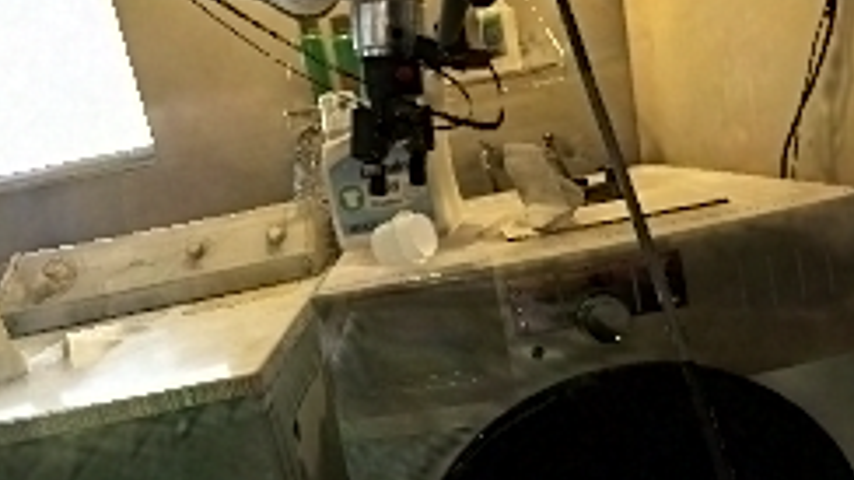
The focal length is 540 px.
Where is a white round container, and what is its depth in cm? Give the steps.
Position in the image: (390, 250)
Edges: (371, 238), (437, 238)
Size in the image = 437 - 371 = 66 px
Physical size: about 8.9 cm
Depth = focal length * physical size / size in the image = 540 * 8.9 / 66 = 72.8 cm
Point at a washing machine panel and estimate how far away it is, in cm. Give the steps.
Position in the image: (379, 327)
Edges: (325, 360), (503, 327)
Size in the image = sqrt((503 - 325)^2 + (360 - 327)^2) = 181 px
Physical size: about 21.8 cm
Depth = focal length * physical size / size in the image = 540 * 21.8 / 181 = 65.0 cm
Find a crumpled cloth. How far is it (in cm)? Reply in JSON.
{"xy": [551, 190], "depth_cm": 74.3}
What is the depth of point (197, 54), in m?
1.49
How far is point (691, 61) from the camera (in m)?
1.20
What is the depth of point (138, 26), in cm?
146.9
